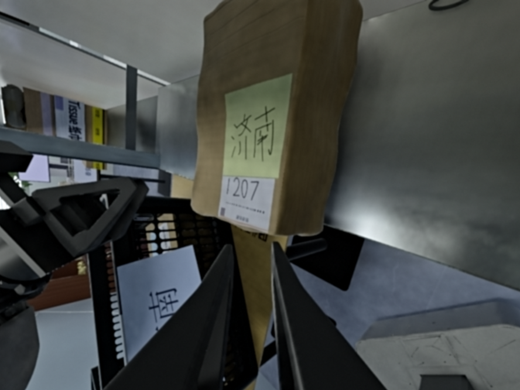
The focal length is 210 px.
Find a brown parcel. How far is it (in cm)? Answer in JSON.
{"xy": [259, 179], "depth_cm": 17.9}
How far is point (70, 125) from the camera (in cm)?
91.2
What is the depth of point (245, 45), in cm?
17.5
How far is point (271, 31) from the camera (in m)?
0.157
